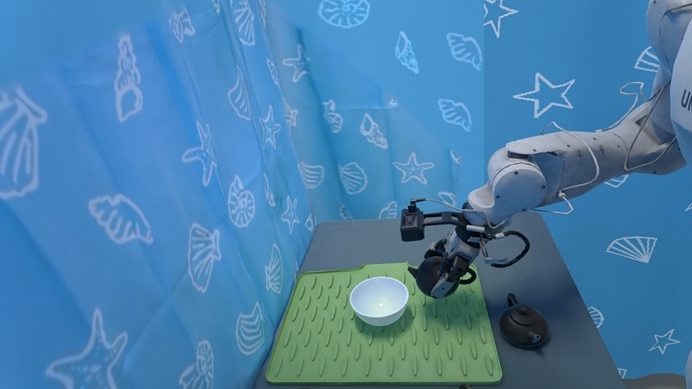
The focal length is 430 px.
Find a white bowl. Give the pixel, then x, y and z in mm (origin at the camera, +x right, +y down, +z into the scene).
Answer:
[390,302], at (89, 216, 854)

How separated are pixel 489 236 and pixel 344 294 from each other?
37.3cm

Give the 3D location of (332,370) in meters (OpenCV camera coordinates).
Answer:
(-0.023, 0.307, 0.748)

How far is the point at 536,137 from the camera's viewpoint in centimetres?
68.5

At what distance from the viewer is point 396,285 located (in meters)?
0.848

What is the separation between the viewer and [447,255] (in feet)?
2.442

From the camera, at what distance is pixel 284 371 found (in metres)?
0.760

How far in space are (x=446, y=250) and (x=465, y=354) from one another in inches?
7.03

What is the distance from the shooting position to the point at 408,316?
83.6cm

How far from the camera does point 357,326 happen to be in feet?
2.733

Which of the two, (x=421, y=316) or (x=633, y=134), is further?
(x=421, y=316)

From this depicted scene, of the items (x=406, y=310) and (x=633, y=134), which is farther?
(x=406, y=310)

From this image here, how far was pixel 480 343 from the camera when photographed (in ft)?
2.469

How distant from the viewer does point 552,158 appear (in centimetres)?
67.1

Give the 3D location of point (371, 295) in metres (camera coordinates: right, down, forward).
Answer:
(0.051, 0.203, 0.864)

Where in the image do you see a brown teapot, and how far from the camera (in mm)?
(427, 284), 769 mm

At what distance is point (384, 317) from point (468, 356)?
0.156m

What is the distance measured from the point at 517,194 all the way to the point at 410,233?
0.578 ft

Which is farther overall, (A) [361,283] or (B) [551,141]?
(A) [361,283]
